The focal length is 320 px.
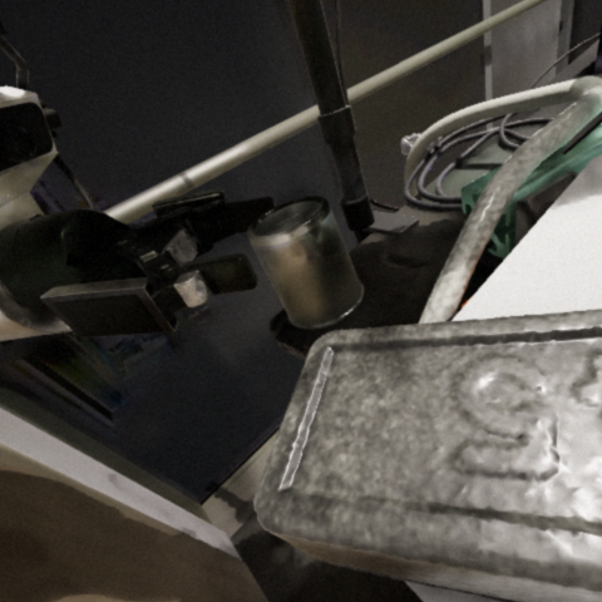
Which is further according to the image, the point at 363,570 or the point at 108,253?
the point at 108,253

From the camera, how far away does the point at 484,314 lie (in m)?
0.101

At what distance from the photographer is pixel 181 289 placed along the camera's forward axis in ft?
0.638

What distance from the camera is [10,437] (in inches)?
24.65

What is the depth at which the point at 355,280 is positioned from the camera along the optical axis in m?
0.229

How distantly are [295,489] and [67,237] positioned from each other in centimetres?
23.5

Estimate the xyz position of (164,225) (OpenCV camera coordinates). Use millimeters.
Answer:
(-89, -50, 263)

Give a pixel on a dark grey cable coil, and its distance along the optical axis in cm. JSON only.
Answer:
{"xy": [504, 127], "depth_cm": 38.5}

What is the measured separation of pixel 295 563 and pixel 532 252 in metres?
1.105

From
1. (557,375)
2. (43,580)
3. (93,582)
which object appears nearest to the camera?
(557,375)

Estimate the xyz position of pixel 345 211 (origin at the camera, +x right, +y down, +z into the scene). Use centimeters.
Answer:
(4.9, -8.0, 30.9)

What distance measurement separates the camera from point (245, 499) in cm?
111.3

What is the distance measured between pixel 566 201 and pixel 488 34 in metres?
1.834

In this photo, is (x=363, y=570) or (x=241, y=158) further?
(x=241, y=158)

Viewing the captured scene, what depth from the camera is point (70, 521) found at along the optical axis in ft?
1.755

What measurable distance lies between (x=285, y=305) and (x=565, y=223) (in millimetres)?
168

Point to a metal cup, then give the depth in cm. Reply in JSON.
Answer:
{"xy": [311, 232], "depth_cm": 19.6}

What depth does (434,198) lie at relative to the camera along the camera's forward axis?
0.295 m

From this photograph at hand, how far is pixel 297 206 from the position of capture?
230mm
